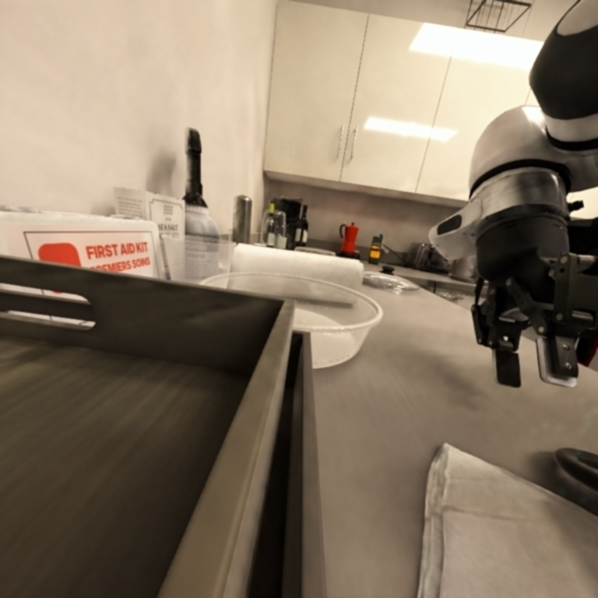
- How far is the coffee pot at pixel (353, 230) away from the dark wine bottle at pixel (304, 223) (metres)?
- 0.370 metres
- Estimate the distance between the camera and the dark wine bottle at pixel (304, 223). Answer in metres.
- 1.393 metres
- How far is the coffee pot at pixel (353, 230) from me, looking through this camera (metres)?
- 1.547 metres
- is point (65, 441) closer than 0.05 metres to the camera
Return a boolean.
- False
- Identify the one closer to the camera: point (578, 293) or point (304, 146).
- Point (578, 293)
